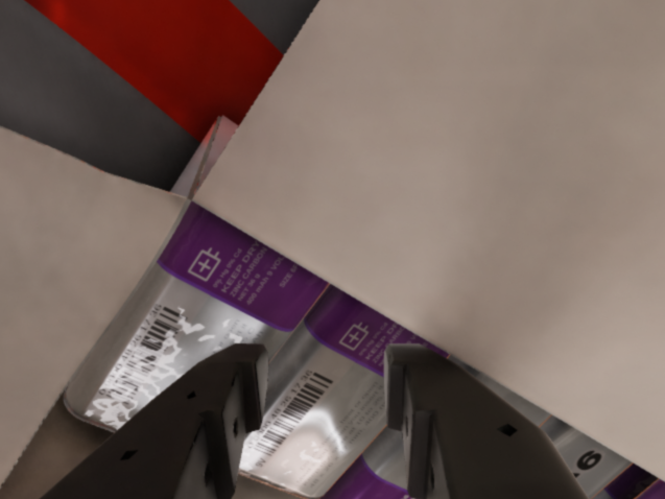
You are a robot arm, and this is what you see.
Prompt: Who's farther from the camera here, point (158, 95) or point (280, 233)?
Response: Point (158, 95)

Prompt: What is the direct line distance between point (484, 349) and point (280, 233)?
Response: 29 millimetres

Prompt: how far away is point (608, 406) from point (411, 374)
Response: 29 millimetres

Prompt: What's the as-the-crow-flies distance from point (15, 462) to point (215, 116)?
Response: 55 millimetres

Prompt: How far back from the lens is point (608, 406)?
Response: 70 millimetres

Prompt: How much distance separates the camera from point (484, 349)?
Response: 64 millimetres

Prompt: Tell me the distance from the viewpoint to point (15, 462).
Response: 66 millimetres

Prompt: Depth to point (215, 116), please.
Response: 87 millimetres

